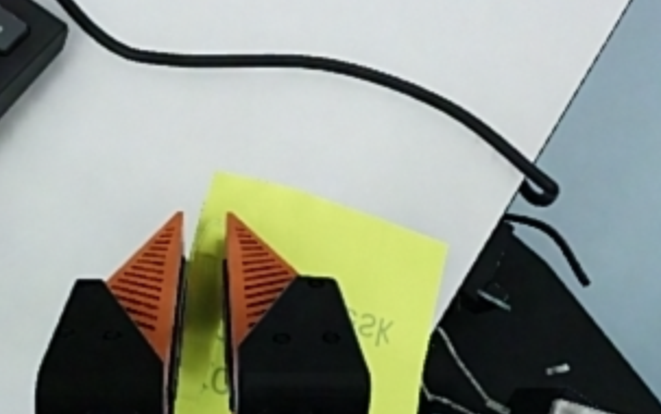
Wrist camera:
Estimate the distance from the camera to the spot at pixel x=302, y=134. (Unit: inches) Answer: 12.4 in
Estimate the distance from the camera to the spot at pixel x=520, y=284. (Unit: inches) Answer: 40.3 in
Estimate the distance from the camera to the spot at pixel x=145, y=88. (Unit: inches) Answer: 12.2 in
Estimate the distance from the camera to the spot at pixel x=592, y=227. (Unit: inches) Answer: 46.6 in
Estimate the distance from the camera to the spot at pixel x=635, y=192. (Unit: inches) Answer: 47.5 in
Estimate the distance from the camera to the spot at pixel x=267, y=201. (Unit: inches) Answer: 8.6 in
